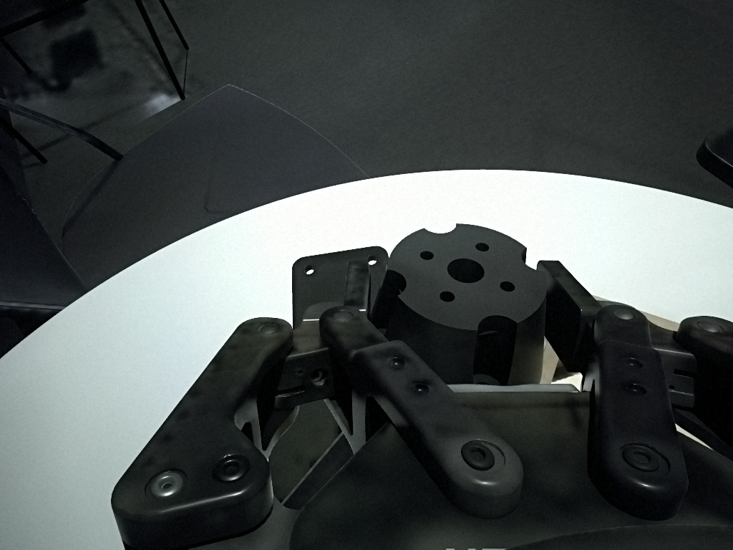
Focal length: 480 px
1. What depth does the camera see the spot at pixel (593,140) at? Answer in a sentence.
It's about 174.9 cm away.
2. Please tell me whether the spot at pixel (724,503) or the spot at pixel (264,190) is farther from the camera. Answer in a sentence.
I'd go with the spot at pixel (264,190).
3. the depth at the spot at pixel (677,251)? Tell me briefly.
Roughly 34.5 cm.
